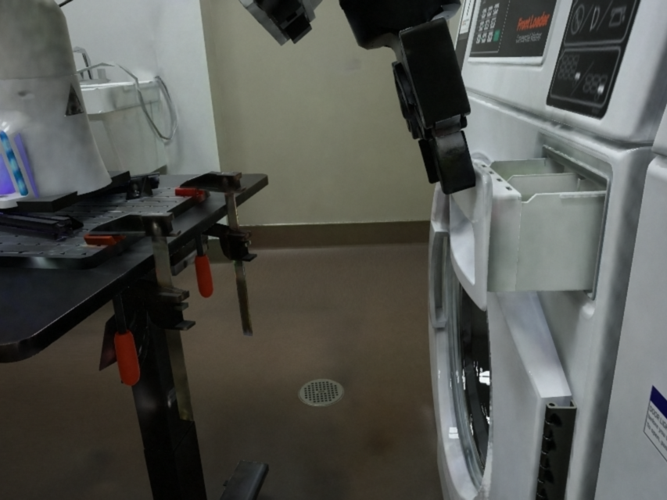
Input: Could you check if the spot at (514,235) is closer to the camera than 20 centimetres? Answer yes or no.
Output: No
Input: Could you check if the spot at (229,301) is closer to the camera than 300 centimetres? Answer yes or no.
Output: Yes
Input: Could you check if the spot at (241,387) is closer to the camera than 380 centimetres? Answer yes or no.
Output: Yes
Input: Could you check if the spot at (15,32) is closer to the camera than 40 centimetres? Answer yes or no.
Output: No
